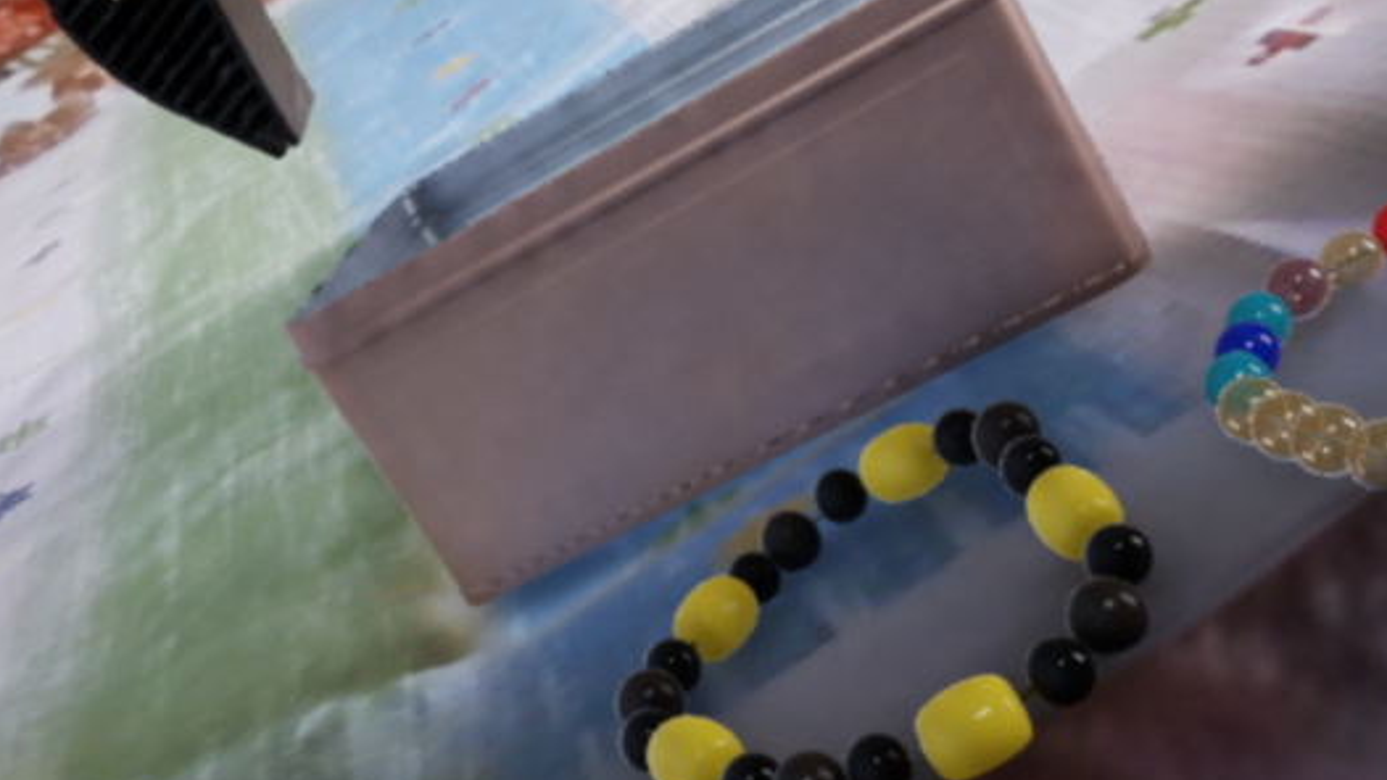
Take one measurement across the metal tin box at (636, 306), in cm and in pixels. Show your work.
True size ≈ 14.5 cm
Endpoints: (371, 458), (1054, 68)
Apparent size = √((1054 − 371)² + (458 − 68)²) = 787 px
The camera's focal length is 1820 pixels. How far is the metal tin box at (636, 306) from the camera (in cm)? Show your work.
Depth = focal length × true size ÷ apparent size = 1820 × 14.5 ÷ 787 = 33.5 cm
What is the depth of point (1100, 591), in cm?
22.7
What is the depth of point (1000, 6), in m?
0.309
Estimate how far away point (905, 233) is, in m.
0.323
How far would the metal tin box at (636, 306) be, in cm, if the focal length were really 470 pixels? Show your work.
Depth = focal length × true size ÷ apparent size = 470 × 14.5 ÷ 787 = 8.7 cm
